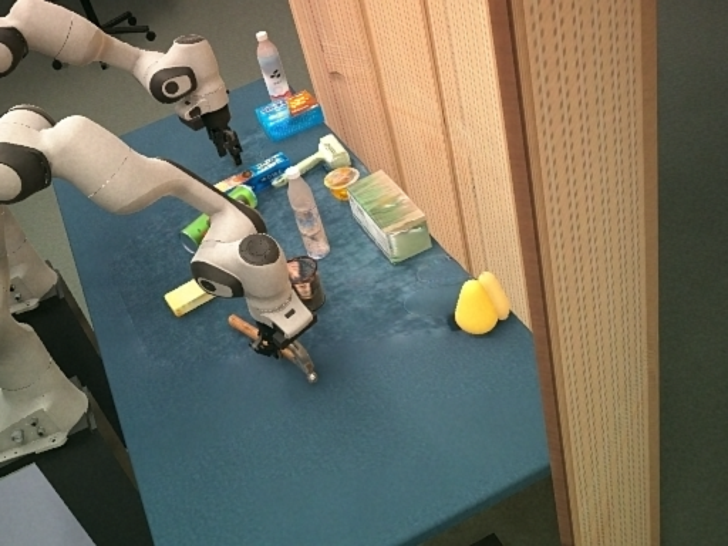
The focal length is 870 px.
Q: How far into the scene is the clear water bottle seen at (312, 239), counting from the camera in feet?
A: around 6.6 ft
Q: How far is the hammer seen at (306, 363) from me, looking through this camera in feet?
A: around 5.6 ft
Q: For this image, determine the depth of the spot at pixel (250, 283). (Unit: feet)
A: around 5.0 ft
